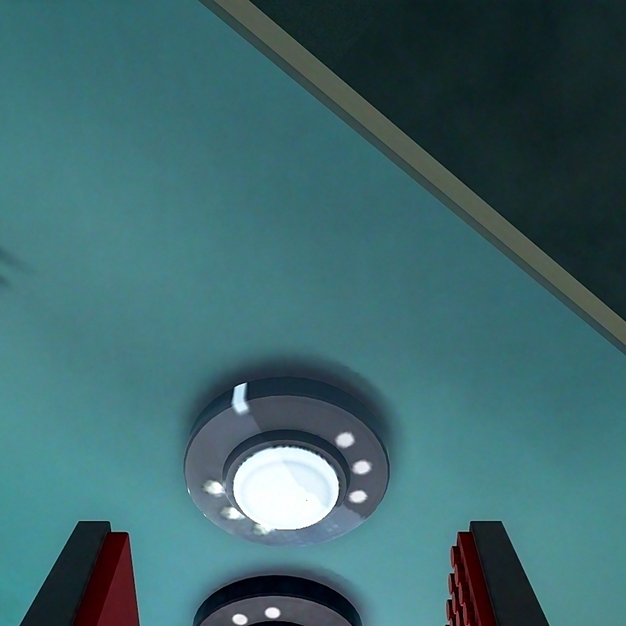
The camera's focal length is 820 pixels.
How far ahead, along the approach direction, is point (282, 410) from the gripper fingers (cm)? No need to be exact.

Approx. 2 centimetres

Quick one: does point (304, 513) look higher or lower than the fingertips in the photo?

Higher

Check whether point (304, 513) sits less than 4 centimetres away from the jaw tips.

Yes

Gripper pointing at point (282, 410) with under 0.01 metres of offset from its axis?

No

